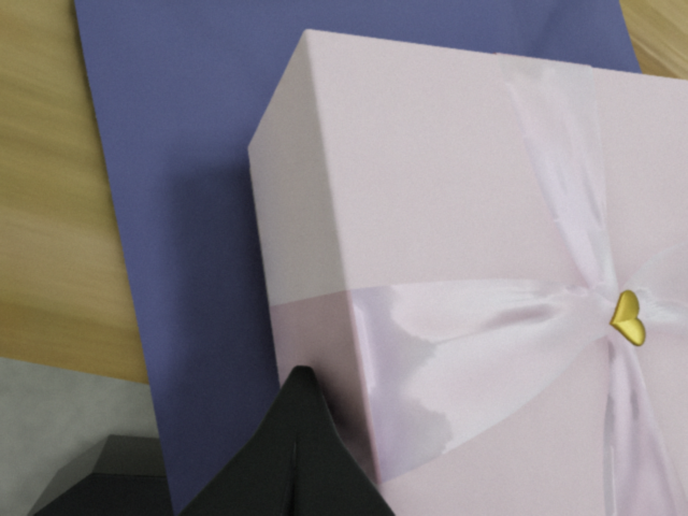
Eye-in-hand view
Pointing the fingers straight at the point at (202, 229) calls for a shift of 3.9cm to the left and 1.8cm up.
In its own frame, the gripper should go toward the point at (332, 157) by 0.9cm to the right and 5.8cm up.
The sideways correction needed to align the end effector with the point at (25, 343) is 8.7cm to the left.
The approach-axis offset between the TCP and the point at (332, 157) is 0.5cm.
The forward offset of the point at (25, 343) from the gripper's fingertips along the tool axis is 2.3cm.
